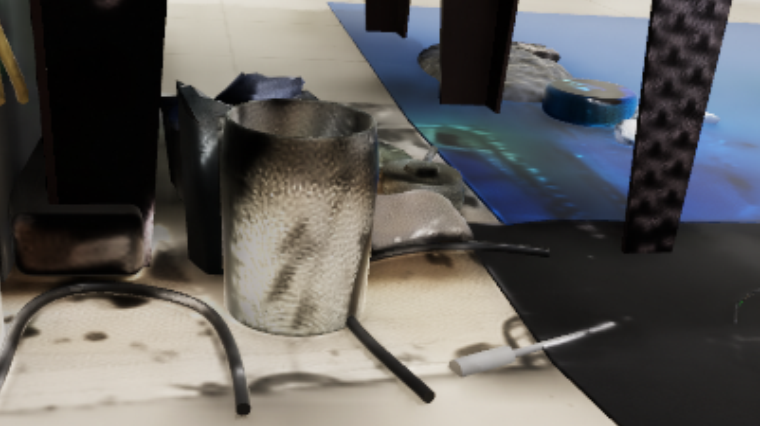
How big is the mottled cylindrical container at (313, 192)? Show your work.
True size ≈ 15.9 cm
Edges: (299, 98), (299, 337)
Size in pixels = 337 - 98 = 239 px
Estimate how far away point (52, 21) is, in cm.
56.0
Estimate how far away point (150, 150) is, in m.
0.61
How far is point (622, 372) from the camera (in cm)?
55.7
